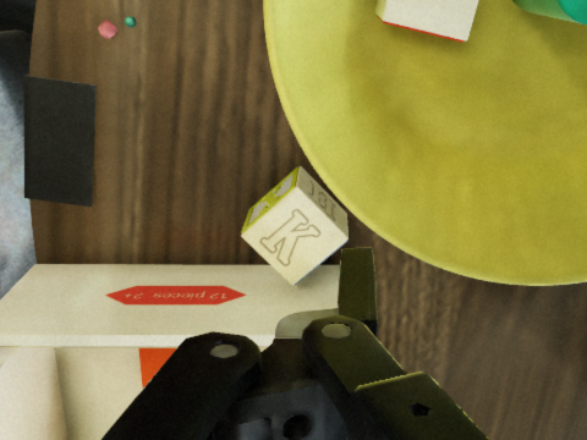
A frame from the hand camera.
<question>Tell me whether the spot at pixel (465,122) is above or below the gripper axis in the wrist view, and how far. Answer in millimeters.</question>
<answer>12 up</answer>
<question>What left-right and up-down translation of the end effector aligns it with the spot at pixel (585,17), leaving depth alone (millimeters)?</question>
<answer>37 right; 56 up</answer>
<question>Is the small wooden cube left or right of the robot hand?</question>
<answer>left</answer>
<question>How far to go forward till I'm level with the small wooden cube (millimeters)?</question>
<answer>93</answer>
